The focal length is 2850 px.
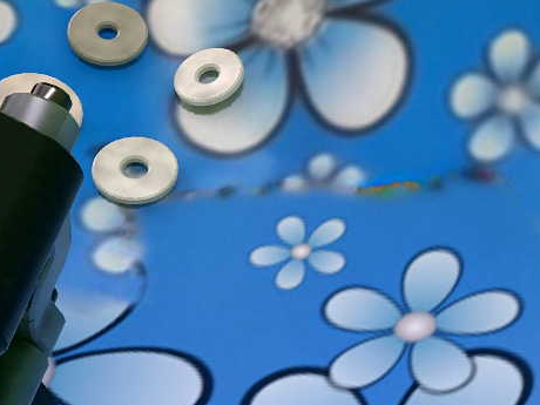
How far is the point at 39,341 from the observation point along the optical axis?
0.373 m

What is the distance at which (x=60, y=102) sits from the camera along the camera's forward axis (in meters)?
0.339

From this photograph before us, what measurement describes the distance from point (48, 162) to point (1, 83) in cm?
22.4

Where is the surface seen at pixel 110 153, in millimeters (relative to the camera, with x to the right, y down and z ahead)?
(-30, -9, 544)

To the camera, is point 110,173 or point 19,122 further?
point 110,173

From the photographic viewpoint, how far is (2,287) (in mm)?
325

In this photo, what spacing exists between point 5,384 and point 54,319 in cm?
1.1

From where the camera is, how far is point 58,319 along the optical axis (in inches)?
14.78

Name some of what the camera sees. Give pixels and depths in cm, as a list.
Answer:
- washer [93,19]: 56.6 cm

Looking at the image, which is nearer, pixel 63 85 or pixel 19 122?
pixel 19 122

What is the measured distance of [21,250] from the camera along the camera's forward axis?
0.327 m

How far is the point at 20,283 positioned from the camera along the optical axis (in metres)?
0.327

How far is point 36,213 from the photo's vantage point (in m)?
0.329

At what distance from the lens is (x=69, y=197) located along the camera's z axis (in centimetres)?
33.4

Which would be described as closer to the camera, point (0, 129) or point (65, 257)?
point (0, 129)

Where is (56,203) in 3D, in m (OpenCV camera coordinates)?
(-0.025, 0.000, 0.332)
